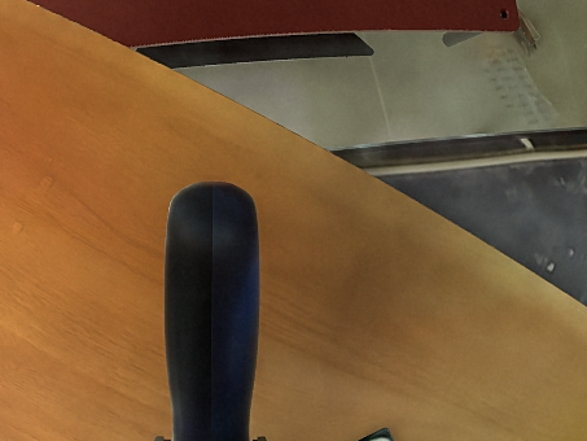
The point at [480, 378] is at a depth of 25.4 cm.
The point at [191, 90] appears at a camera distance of 20.6 cm.
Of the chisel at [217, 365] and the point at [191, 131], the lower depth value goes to the chisel at [217, 365].
